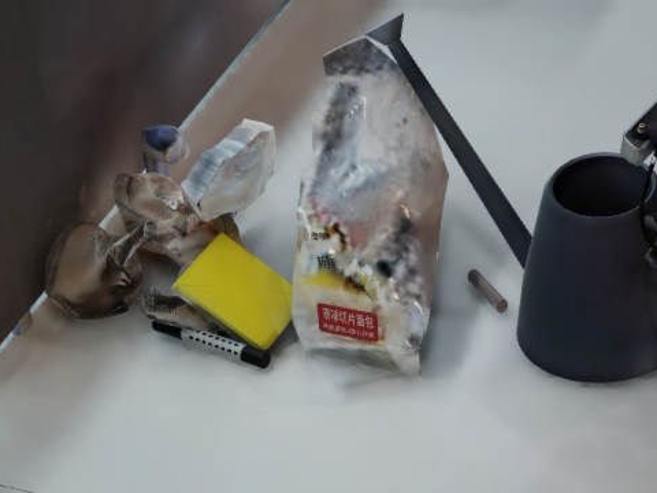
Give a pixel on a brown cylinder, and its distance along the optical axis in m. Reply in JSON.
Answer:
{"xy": [493, 297], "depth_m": 2.050}

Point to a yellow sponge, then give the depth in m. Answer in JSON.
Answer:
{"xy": [221, 281], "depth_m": 2.041}

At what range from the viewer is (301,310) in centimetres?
201.9

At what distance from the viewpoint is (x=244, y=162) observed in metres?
2.030

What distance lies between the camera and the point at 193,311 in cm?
205.0

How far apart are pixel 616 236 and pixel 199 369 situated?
420 millimetres

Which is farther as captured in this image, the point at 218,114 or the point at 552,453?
the point at 218,114

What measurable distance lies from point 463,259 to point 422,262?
0.452 feet

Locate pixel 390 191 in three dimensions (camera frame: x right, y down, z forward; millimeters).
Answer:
(58, -52, 2023)

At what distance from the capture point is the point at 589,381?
1.954m

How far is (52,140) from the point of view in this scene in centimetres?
209.2

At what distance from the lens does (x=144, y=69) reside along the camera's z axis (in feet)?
7.345

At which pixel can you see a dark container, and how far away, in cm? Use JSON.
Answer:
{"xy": [583, 300], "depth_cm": 191.8}

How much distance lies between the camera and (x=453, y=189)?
2.223 m

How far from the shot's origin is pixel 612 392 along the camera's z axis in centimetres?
194.6

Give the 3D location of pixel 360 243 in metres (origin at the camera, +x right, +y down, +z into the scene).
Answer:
(0.030, -0.003, 1.997)

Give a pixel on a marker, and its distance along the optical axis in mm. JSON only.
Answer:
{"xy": [195, 337], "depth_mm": 2053}

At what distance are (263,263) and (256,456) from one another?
0.213m

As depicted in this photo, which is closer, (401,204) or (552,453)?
(552,453)

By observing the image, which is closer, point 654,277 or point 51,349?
point 654,277

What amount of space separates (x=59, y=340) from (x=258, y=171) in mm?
257
